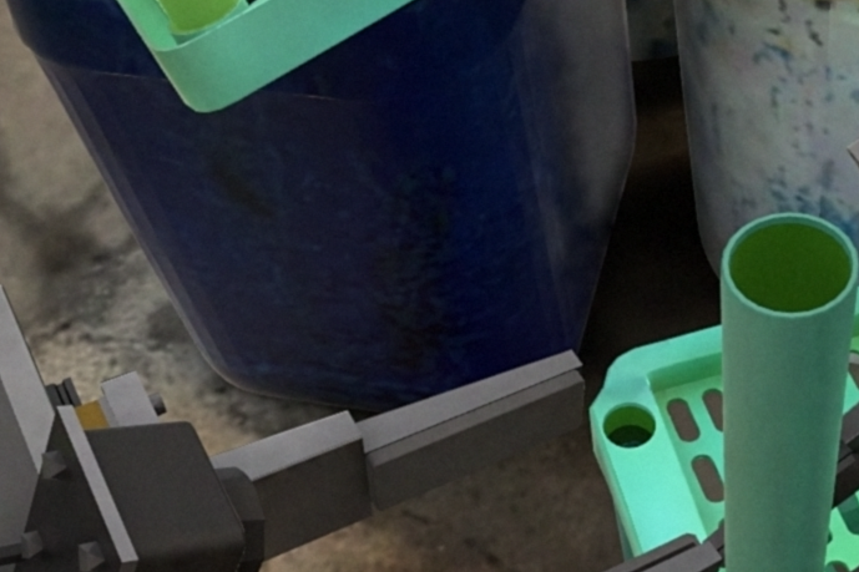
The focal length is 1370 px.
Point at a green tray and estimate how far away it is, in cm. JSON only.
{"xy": [183, 0], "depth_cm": 39.8}
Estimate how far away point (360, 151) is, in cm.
64.0
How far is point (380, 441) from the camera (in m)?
0.239
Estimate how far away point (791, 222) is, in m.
0.239
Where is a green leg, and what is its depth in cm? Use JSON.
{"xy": [798, 345], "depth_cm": 23.1}
